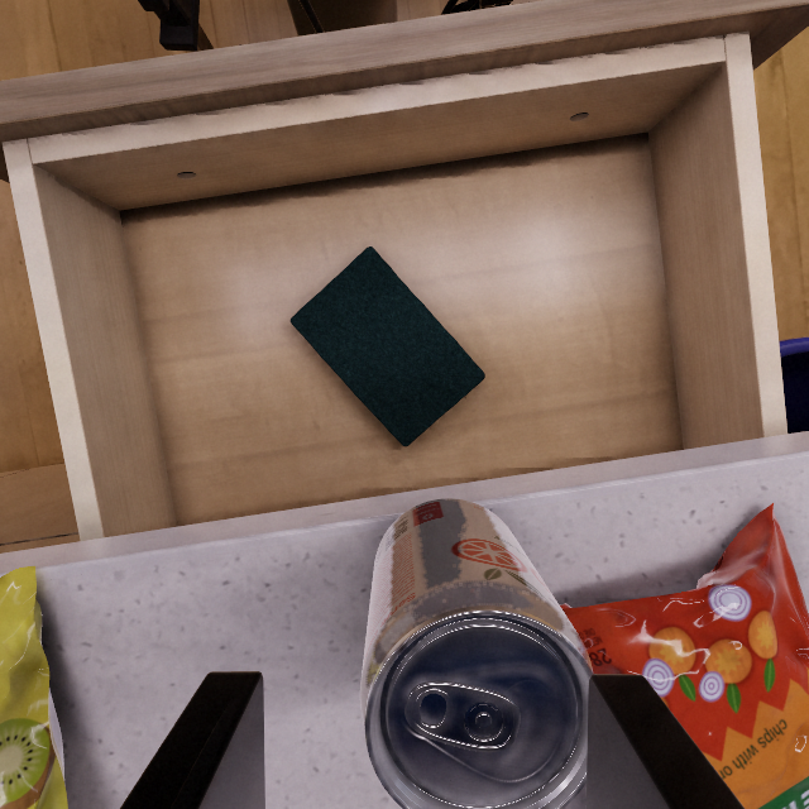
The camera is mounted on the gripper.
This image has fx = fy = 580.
What translation, sideways and vertical only, points the jaws at the dark green sponge at <359, 305>?
=> Left 0.030 m, up 0.086 m.
What translation, sideways and vertical only, points the jaws at pixel <770, 51>?
=> Right 0.191 m, up 0.215 m.
In the direction the gripper is pointing, how far off is the dark green sponge at <359, 305>?
=> 0.288 m.
depth from camera for pixel <563, 444>
=> 0.386 m.
fingertips—pixel <738, 611> distance?
=> 0.159 m.
Which direction, left or right, aligns the end effector with pixel <563, 444>?
=> Right.
